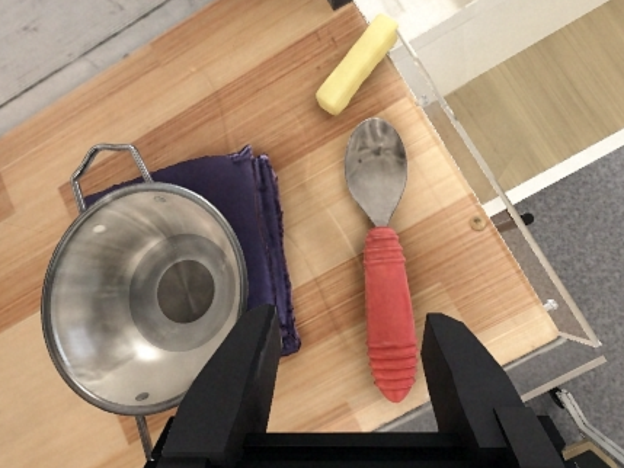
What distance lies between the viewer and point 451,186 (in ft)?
0.49

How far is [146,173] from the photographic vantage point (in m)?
0.15

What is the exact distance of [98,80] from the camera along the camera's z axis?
206 millimetres

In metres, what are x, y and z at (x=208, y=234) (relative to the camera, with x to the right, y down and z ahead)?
(-0.050, 0.000, 0.162)

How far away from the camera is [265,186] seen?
0.17m

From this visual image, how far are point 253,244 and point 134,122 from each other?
0.355 feet

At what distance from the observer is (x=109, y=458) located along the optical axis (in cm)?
17.7

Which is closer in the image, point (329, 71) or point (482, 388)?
point (482, 388)

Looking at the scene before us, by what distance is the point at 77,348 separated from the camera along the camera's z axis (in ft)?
0.51

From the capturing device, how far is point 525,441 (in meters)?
0.06

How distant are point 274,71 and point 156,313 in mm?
145

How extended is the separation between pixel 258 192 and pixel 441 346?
11.7cm

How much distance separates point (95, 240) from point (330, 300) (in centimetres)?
11.6

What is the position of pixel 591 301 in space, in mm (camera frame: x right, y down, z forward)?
(626, 150, 612)

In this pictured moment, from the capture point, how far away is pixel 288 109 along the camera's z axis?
0.572 feet

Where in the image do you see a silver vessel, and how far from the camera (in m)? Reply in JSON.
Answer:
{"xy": [179, 272], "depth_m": 0.169}

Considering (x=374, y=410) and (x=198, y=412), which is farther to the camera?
(x=374, y=410)

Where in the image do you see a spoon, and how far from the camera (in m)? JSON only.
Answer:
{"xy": [380, 163], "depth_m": 0.156}
